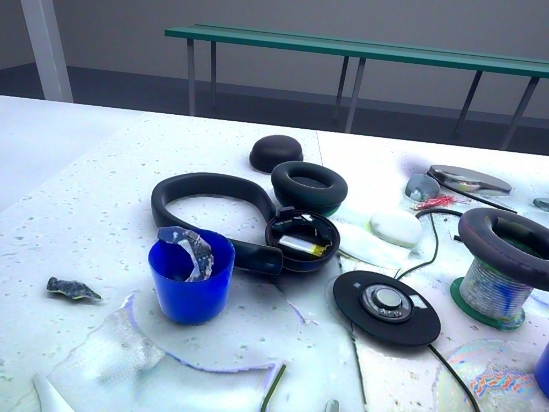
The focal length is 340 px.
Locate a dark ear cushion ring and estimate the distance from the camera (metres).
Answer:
(535, 276), 0.243 metres

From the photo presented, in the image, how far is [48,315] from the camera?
261mm

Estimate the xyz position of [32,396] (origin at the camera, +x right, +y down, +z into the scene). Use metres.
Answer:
(-0.150, 0.118, 0.209)

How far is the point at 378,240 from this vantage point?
377mm

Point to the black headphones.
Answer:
[309,237]

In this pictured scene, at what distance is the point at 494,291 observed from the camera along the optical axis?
286 millimetres

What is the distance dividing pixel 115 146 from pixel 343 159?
1.255 feet

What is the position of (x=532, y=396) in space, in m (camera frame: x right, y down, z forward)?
(0.184, 0.136, 0.241)

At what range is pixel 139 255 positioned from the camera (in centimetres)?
32.9

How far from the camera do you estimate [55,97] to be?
71.6 centimetres

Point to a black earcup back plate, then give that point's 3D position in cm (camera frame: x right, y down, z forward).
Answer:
(408, 326), at (10.7, 9.6, 26.9)

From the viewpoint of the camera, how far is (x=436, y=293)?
1.058ft

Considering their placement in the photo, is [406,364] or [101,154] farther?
[101,154]

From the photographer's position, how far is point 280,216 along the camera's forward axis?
360 mm

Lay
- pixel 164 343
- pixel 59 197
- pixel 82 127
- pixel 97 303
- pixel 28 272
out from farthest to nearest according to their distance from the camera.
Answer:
1. pixel 82 127
2. pixel 59 197
3. pixel 28 272
4. pixel 97 303
5. pixel 164 343

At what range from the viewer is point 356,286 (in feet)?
0.997

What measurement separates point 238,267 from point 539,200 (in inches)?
18.46

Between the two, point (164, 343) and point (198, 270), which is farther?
point (198, 270)

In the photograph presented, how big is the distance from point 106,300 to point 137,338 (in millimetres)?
50

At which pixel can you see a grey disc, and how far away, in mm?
[482,184], 523 mm

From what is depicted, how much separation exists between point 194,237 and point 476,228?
0.236 metres
